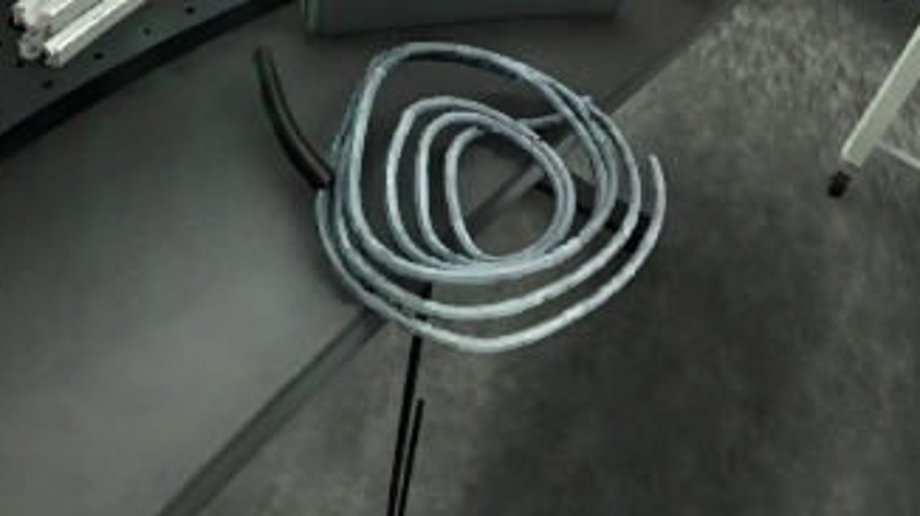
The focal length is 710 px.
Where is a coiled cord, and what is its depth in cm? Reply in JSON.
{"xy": [351, 170], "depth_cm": 21.6}
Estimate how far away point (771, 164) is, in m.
1.750
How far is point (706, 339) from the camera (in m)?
1.295
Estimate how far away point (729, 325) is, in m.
1.335
